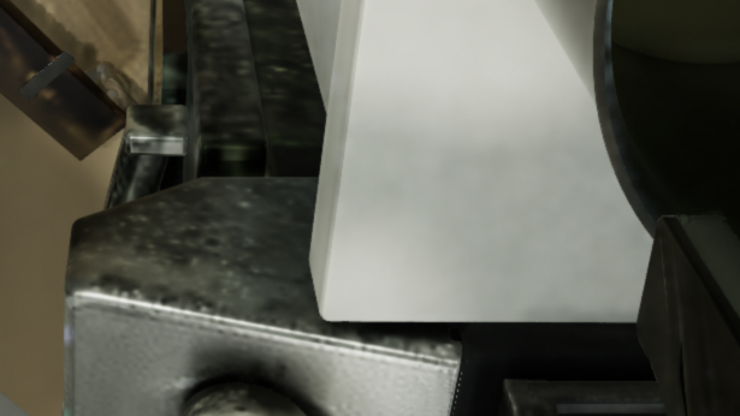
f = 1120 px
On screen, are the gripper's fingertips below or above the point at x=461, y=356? above
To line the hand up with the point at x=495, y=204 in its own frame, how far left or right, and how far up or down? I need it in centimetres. 7.0 centimetres to the right, 11.0 centimetres down
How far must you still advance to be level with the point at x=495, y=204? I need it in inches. 6.2 inches
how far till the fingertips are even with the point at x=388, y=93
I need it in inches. 6.1 inches
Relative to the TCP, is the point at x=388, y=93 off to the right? yes
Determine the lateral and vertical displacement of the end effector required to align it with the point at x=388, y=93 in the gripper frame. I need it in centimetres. 3.4 centimetres to the right, 6.9 centimetres down
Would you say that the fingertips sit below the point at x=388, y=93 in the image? yes
